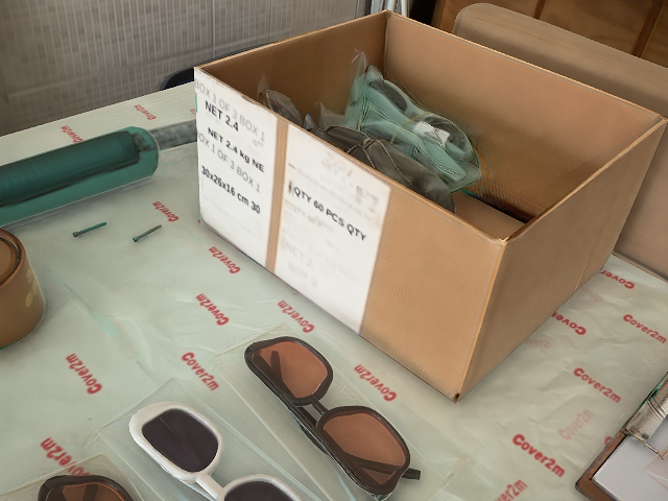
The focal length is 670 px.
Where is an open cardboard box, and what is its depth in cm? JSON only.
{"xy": [521, 238], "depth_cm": 42.0}
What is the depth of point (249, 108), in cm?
52.0
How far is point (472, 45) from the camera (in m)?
0.654
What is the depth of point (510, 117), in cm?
65.0
